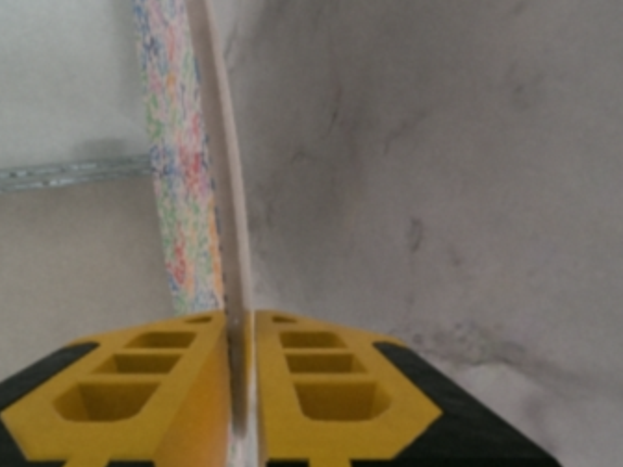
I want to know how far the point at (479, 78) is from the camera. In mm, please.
127 millimetres

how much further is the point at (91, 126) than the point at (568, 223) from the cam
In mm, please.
490 millimetres

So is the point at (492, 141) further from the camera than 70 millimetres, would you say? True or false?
true

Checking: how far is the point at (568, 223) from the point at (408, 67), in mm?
75 millimetres

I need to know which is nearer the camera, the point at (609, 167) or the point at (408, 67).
the point at (609, 167)

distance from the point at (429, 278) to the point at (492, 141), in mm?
53 millimetres

